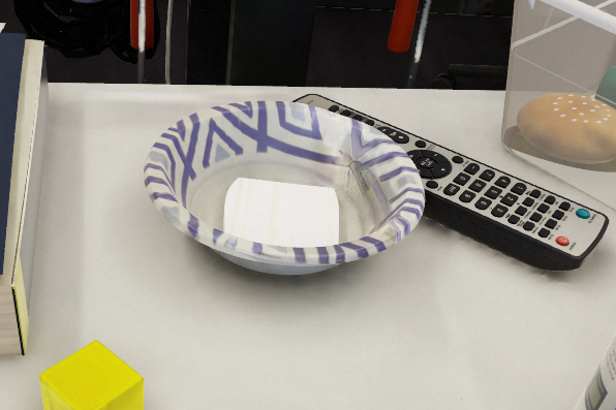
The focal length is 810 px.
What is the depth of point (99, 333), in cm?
38.6
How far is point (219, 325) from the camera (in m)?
0.396
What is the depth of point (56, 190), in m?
0.469
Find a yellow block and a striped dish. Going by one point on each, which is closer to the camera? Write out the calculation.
Yellow block: pixel (109, 390), depth: about 32.0 cm
Striped dish: pixel (250, 148), depth: about 48.5 cm
Depths: 32.0 < 48.5
Closer to the camera: yellow block
